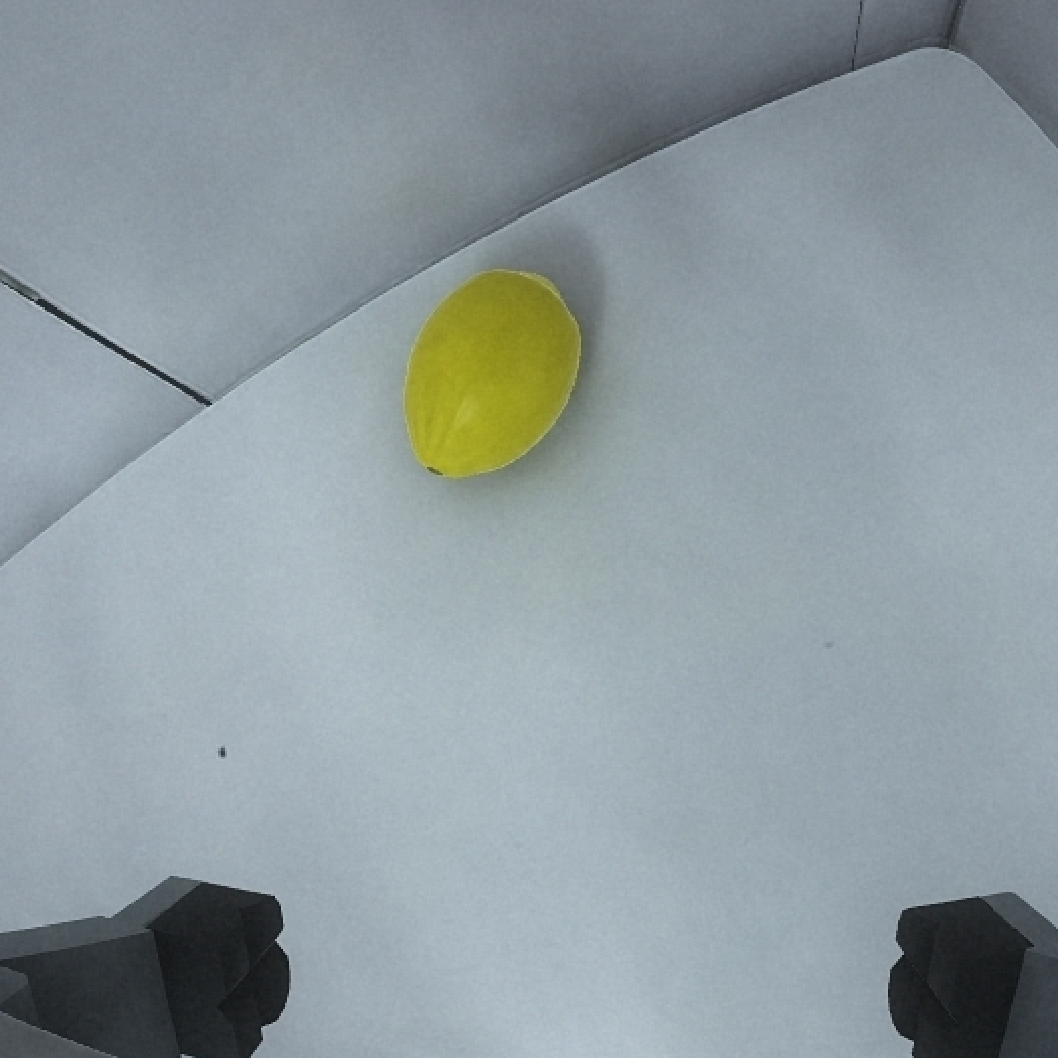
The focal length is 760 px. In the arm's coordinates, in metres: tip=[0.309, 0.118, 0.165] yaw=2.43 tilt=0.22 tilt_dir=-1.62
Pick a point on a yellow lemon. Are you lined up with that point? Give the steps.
Yellow lemon: pixel (494, 405)
Spot straight below the gripper: (671, 774)
Gap right in the picture ≈ -0.059 m
Gap up in the picture ≈ 0.130 m
Picture right, in the arm's axes = (cos(yaw), sin(yaw)) = (cos(2.43), sin(2.43)) = (-0.757, 0.653)
Picture up, in the arm's axes = (-sin(yaw), cos(yaw)) = (-0.653, -0.757)
Move = gap right × picture right + gap up × picture up = -0.059 × (-0.757, 0.653) + 0.130 × (-0.653, -0.757) = (-0.040, -0.137) m
Target = tip + move = (0.309, 0.118) + (-0.040, -0.137) = (0.269, -0.019) m
Length of the move = √((-0.040)² + (-0.137)²) = 0.143 m
Lined up (within 0.02 m)? 0.143 ≥ 0.02, so no
